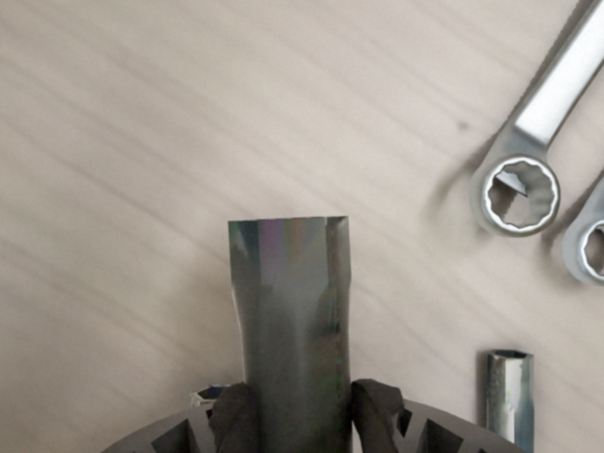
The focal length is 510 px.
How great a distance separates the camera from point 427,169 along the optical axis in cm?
17.1

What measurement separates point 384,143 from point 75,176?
0.341ft

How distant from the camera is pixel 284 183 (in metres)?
0.171

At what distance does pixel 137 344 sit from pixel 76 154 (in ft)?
0.219

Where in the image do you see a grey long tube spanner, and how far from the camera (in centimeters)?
[279,272], 9.6 centimeters

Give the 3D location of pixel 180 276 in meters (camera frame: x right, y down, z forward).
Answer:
(-0.041, 0.017, 0.171)

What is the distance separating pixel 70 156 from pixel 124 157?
0.059 ft

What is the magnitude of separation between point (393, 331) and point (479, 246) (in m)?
0.041

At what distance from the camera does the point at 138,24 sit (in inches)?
6.71

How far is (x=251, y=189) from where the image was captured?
17.1 cm

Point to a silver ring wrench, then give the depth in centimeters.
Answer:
(573,60), 16.2 centimeters

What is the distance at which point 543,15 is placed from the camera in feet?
0.560

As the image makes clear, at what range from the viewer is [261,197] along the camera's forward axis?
171mm

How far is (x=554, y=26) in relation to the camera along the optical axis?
0.560 feet

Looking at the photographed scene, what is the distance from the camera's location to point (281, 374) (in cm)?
9.7

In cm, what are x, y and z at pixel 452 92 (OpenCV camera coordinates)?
(5.1, -4.5, 17.1)
